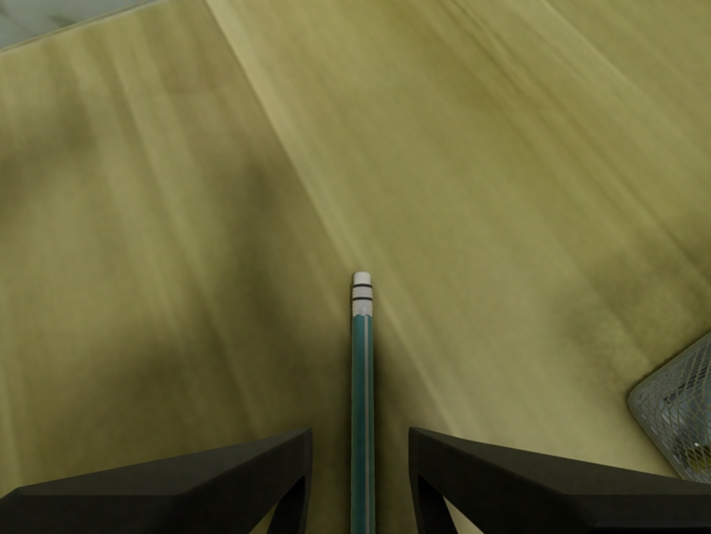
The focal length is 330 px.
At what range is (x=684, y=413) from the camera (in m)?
0.118

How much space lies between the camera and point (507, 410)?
121 millimetres

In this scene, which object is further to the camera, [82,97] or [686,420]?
[82,97]

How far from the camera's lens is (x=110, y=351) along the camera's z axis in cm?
12.8

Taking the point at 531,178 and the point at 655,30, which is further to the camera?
the point at 655,30

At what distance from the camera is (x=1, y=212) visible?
14.7 cm

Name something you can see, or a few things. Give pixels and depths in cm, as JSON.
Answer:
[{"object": "teal pencil", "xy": [359, 461], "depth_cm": 11.0}]

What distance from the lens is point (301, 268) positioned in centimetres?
13.8

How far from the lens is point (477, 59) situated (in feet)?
0.570

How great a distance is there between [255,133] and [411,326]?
0.115 meters

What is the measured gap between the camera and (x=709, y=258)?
139 mm

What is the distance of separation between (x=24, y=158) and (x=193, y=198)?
3.32 inches

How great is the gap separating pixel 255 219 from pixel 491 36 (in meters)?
0.158

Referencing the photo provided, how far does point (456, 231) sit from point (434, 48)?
10.5 centimetres

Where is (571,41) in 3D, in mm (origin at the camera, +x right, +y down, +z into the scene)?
(115, -119, 177)

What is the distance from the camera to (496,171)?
153mm

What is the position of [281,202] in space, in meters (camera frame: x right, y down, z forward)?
(-0.033, -0.029, 0.148)

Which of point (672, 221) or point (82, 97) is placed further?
point (82, 97)
